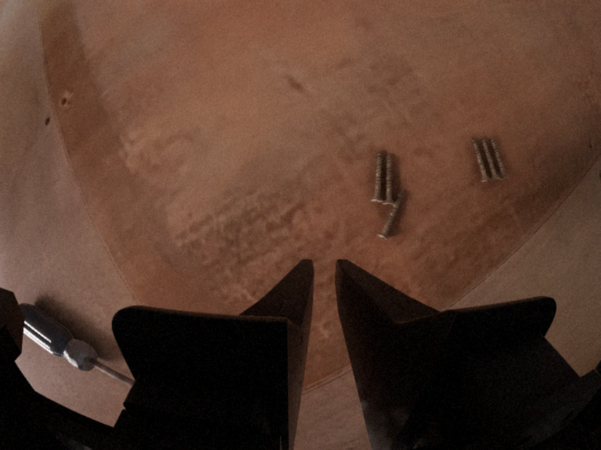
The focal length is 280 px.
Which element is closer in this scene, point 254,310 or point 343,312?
point 254,310

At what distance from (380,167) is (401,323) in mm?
110

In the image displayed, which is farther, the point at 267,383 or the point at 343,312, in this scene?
the point at 343,312

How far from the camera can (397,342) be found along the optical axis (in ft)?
0.17

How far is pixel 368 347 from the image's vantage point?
68 mm

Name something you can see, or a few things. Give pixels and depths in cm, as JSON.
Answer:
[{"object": "blue handled screwdriver", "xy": [58, 347], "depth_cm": 14.0}, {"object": "metal screw", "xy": [388, 201], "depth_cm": 14.4}]

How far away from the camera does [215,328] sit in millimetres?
34

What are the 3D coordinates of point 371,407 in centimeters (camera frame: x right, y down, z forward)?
(2.0, 5.1, 6.3)

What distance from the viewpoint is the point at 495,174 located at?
143mm

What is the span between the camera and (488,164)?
145mm

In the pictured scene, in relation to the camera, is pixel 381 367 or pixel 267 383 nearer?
pixel 267 383

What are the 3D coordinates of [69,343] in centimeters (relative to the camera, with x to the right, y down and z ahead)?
(-17.8, 9.1, 14.5)

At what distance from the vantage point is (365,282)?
3.17 inches

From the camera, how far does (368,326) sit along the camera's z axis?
68mm

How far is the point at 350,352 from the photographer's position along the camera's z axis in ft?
0.27

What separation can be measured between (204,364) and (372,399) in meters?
0.05

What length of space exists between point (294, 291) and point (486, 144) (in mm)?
156

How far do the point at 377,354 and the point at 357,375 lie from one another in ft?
0.07
